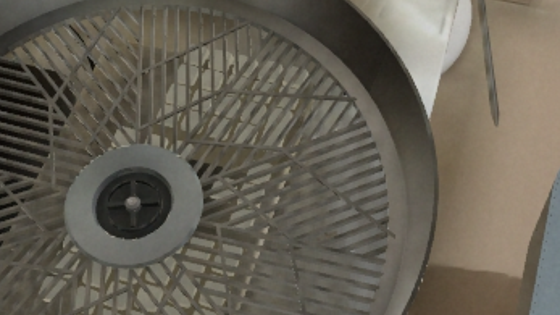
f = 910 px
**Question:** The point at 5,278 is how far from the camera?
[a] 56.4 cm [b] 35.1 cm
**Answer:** a

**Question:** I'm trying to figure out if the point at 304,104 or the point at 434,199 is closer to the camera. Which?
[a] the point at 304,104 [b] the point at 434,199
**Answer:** b

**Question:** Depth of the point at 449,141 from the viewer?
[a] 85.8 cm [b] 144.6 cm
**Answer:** b

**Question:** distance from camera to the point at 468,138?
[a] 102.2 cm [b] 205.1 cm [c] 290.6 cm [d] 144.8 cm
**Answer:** d

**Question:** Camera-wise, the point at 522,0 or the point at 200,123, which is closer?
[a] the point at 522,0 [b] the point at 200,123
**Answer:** b

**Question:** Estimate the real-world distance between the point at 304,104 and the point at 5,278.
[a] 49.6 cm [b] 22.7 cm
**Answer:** b

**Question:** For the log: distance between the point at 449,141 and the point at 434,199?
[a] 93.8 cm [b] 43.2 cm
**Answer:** a

